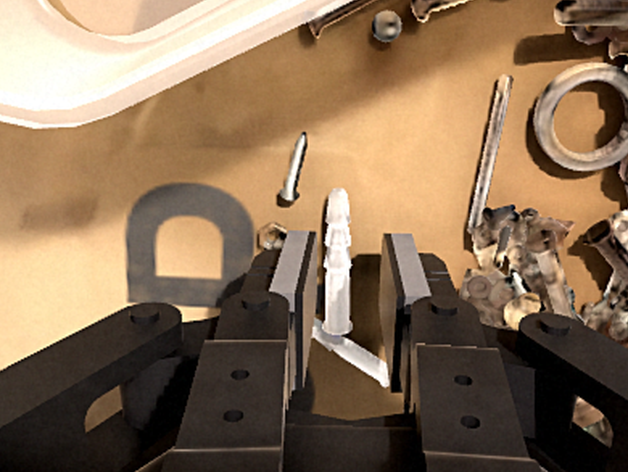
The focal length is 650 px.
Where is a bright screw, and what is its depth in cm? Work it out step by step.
Position in the image: (293, 179)
Opposite edges: (288, 199), (298, 138)
Apparent span = √((298 - 288)² + (199 - 138)²) = 62 px
True span ≈ 1.5 cm
Distance = focal length × true span / apparent span = 650 × 1.5 / 62 = 15.7 cm
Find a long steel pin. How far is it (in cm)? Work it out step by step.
Position in the image: (490, 140)
Opposite edges: (472, 235), (507, 74)
Apparent span = √((507 - 472)² + (235 - 74)²) = 165 px
True span ≈ 4.0 cm
Distance = focal length × true span / apparent span = 650 × 4.0 / 165 = 15.8 cm
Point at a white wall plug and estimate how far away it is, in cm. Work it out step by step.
Position in the image: (337, 242)
Opposite edges: (337, 188), (337, 335)
Apparent span = 335 - 188 = 147 px
True span ≈ 4.0 cm
Distance = focal length × true span / apparent span = 650 × 4.0 / 147 = 17.7 cm
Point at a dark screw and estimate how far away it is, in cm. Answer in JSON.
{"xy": [429, 4], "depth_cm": 14.3}
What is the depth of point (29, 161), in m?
0.162
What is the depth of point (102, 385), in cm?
9.7
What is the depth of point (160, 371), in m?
0.109
